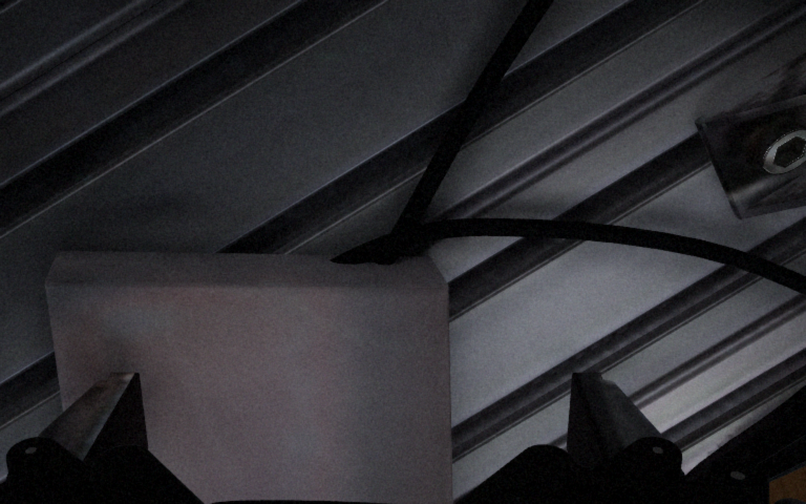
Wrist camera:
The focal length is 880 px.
<question>Is the spot at 771,274 still farther away than 1.3cm along the line the tool tip is pointing? Answer in JSON.</question>
<answer>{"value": true}</answer>
<question>in the cam frame, jaws up or down toward the spot at 771,274
Answer in JSON.</question>
<answer>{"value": "up"}</answer>
<question>The spot at 555,175 closer than 3cm to the fingertips? Answer in JSON.</question>
<answer>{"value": false}</answer>
<question>how far in front of the tool tip is the spot at 660,281, along the approach
(Unit: centimetres) Answer in JSON.</question>
<answer>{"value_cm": 3.5}</answer>
<question>From the wrist camera, does the spot at 660,281 show up left or right of the gripper? Answer in JSON.</question>
<answer>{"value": "right"}</answer>
